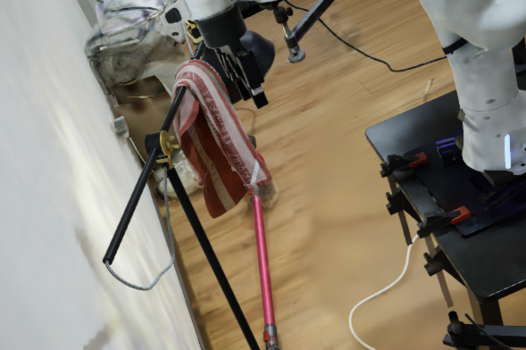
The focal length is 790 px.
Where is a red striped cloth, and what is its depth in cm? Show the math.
Position in the image: (230, 178)
Edges: (181, 149), (239, 119)
Size in the image = √((239 - 181)² + (149 - 119)²) = 65 px
Actual size ≈ 14.4 cm
Distance from the camera = focal length × actual size / size in the image = 790 × 14.4 / 65 = 175.0 cm
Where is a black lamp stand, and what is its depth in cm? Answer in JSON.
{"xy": [162, 141], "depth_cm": 137.6}
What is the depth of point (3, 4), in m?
1.973
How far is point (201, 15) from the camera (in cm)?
125.5
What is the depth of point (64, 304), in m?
1.230
